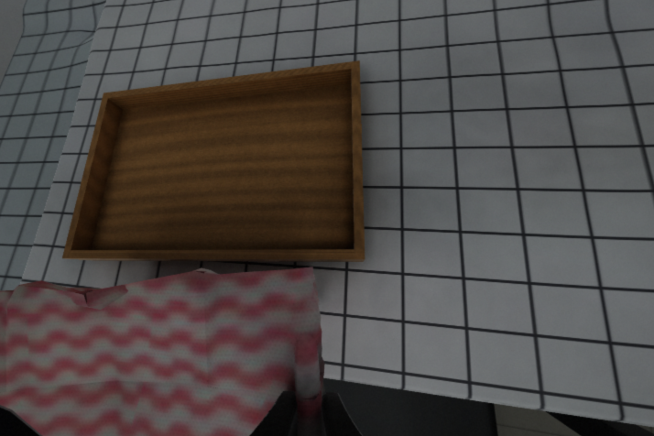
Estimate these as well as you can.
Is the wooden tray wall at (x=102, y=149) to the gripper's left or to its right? left
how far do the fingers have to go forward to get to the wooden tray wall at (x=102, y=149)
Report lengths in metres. 0.144
